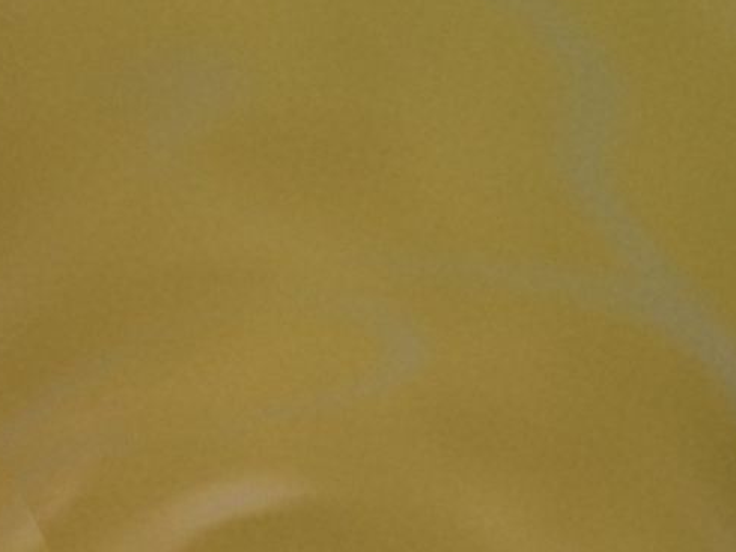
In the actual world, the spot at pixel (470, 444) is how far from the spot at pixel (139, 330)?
About 4 cm apart.
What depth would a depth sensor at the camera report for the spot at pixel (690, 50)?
Around 7 cm.
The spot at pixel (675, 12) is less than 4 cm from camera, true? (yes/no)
no
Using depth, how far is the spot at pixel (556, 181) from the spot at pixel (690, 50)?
Around 2 cm.
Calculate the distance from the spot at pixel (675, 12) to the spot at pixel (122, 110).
4 cm or so.
